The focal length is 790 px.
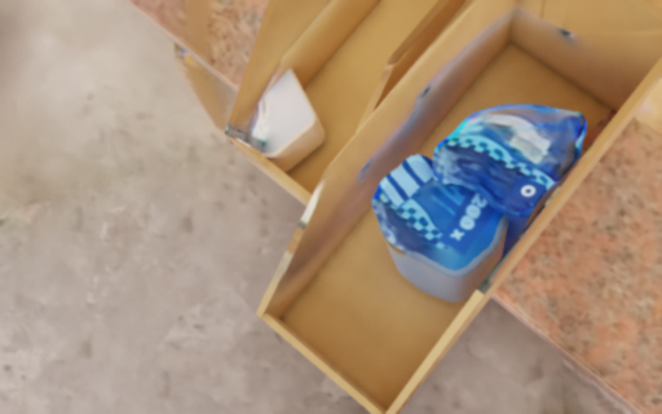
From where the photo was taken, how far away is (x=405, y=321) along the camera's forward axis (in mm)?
998

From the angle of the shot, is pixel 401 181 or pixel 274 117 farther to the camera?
pixel 274 117

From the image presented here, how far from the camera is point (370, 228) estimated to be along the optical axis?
103.2cm

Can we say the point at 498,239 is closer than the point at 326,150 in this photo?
Yes

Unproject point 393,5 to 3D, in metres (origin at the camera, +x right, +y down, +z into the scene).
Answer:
(0.088, -0.283, 1.111)

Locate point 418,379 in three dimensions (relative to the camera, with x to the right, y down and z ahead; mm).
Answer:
(93, 184, 839)

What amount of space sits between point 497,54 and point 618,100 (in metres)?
0.170

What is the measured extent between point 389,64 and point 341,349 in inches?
14.70

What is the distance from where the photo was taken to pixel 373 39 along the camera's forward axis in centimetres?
110.3

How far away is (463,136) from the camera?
2.644ft

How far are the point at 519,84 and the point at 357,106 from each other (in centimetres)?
21.8

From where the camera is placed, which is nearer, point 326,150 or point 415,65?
point 415,65

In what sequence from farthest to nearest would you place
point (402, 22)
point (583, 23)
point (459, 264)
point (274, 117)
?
1. point (402, 22)
2. point (274, 117)
3. point (583, 23)
4. point (459, 264)

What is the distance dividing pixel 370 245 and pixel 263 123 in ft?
0.687

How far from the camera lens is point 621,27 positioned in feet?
2.805

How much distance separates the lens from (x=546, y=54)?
3.384 ft

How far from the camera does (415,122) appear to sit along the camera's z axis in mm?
940

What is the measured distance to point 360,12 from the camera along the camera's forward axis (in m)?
1.087

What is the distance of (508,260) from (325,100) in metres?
0.429

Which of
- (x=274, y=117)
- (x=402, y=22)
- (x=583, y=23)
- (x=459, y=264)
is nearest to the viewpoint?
(x=459, y=264)

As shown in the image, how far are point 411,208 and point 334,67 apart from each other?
1.137 feet

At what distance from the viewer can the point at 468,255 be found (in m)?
0.810

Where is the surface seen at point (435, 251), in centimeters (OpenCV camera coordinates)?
(10.8, 4.6, 81.5)
